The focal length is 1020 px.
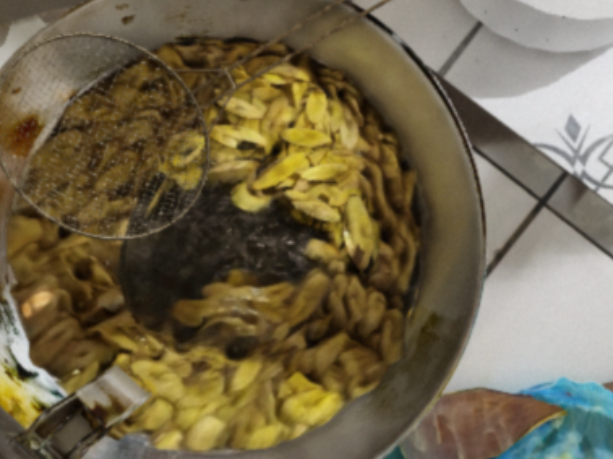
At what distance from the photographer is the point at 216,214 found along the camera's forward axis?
116.1 centimetres

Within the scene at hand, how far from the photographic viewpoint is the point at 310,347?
1132 mm

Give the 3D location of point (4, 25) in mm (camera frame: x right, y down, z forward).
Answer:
(-407, -274, 1350)

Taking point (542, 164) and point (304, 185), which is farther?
point (542, 164)

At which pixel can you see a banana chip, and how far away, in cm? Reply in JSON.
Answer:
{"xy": [355, 210], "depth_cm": 113.7}

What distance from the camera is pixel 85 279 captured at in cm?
114.2

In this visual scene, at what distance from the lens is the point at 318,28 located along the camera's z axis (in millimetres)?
1142

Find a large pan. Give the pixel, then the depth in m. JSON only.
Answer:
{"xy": [373, 432], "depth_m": 1.086}

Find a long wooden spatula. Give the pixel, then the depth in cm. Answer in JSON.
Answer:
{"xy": [453, 420], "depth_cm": 124.2}

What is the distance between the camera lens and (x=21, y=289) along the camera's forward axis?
115.3cm

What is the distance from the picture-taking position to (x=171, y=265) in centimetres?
115.6

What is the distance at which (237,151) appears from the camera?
1152 millimetres

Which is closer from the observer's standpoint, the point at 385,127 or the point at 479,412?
the point at 385,127

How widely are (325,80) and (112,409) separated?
0.429 m

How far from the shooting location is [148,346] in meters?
1.132

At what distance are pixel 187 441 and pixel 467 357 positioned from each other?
1.212ft

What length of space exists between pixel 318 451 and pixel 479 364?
27.8 cm

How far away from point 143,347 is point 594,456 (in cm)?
55.2

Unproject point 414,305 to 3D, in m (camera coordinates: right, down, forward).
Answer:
(0.118, 0.083, 1.138)
